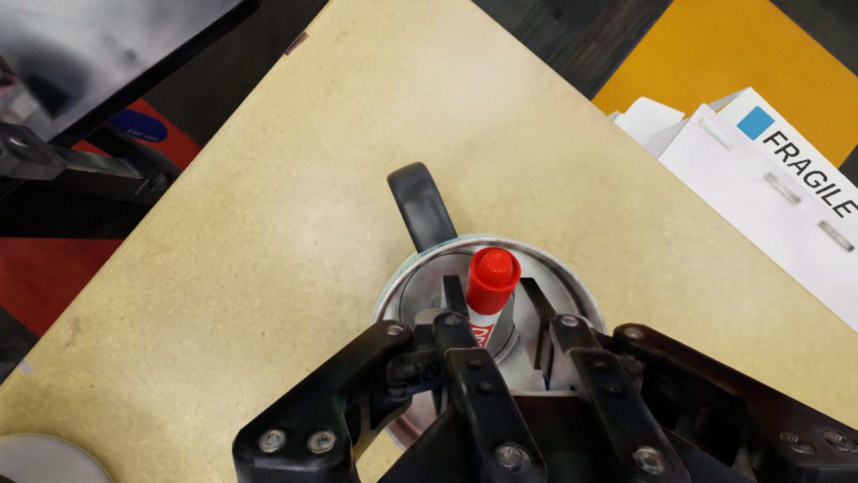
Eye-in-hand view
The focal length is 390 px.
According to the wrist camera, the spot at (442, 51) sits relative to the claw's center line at 11 cm up.
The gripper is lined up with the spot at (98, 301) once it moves 23 cm left and 4 cm down.
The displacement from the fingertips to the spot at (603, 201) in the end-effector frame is 9 cm right, 2 cm up and 9 cm forward.
